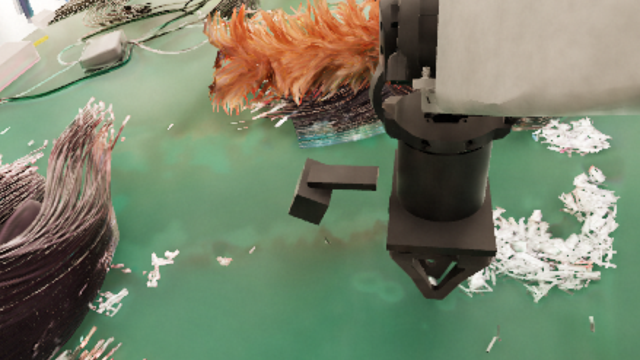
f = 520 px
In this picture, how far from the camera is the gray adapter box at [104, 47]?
It's about 94 centimeters away.

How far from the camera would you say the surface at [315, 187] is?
Approximately 37 centimeters.

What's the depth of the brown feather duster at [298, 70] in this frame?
Approximately 66 centimeters.

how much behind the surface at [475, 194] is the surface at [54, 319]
by 8 centimeters

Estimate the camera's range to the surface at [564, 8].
16 centimeters from the camera.

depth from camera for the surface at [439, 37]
Estimated at 24 centimeters.

